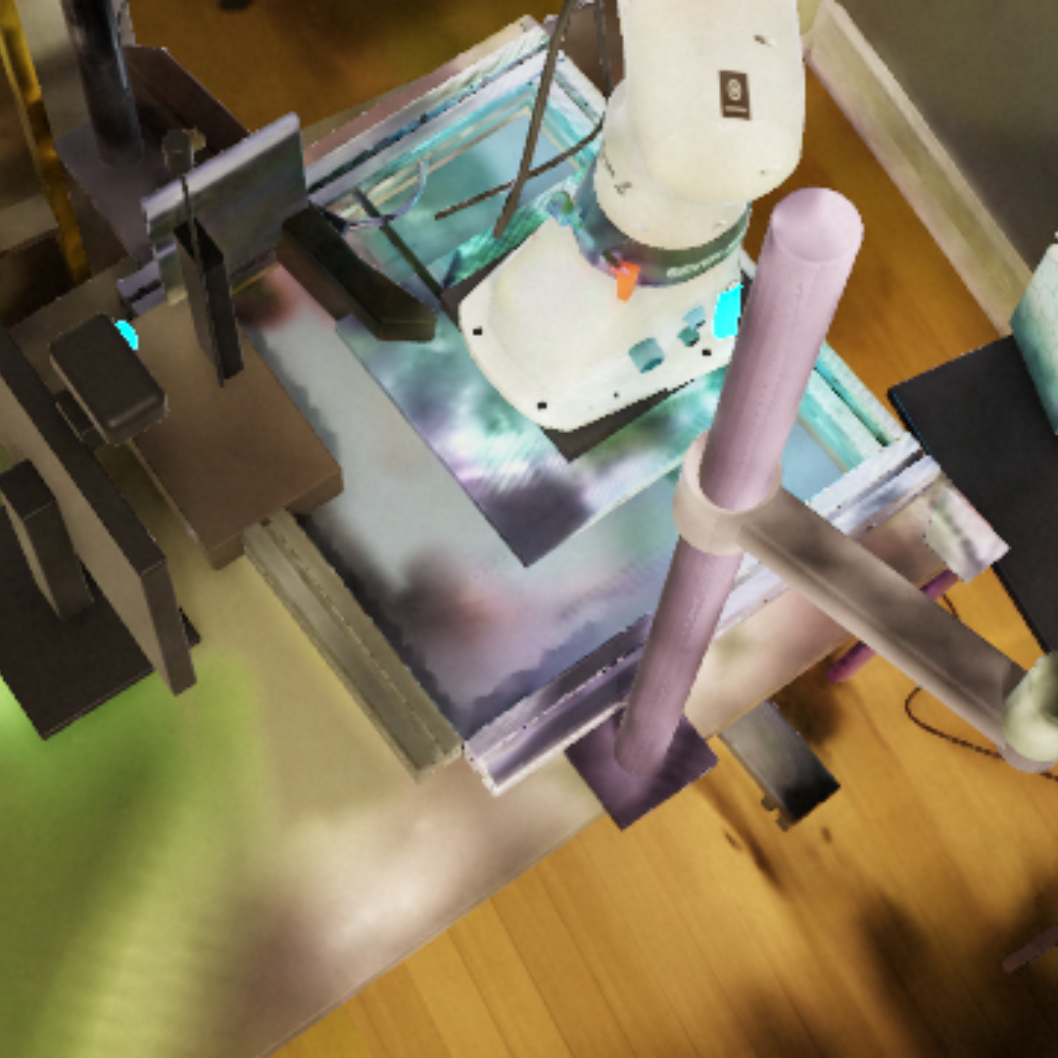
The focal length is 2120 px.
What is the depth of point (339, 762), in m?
1.57
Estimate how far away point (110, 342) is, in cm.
128.1
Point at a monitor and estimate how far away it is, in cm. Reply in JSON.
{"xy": [39, 598], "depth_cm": 160.7}
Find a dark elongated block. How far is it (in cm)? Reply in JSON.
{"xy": [301, 242], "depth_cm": 165.0}
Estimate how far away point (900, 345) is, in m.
2.50
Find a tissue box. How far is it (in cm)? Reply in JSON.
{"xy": [1056, 357], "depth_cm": 168.4}
